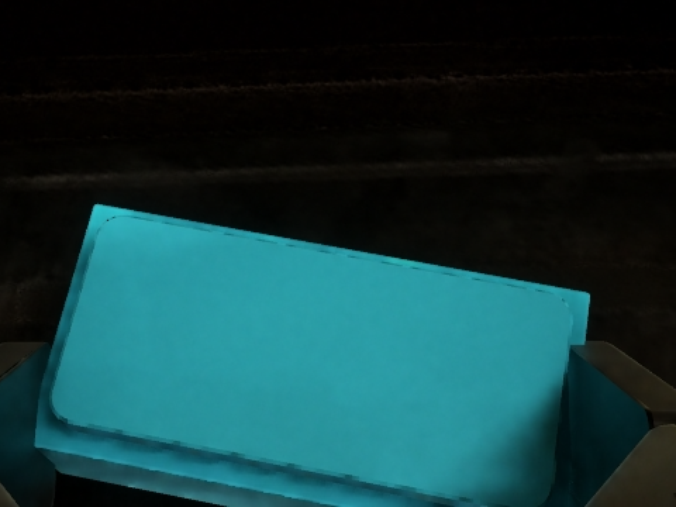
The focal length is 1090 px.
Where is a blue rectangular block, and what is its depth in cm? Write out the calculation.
Position in the image: (196, 358)
Endpoints: (55, 335), (570, 428)
Size in the image = sqrt((570 - 55)^2 + (428 - 335)^2) = 523 px
Actual size: about 6.1 cm
Distance from the camera = focal length * actual size / size in the image = 1090 * 6.1 / 523 = 12.7 cm
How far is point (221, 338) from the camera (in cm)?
12.8
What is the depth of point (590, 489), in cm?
12.0
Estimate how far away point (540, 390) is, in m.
0.126
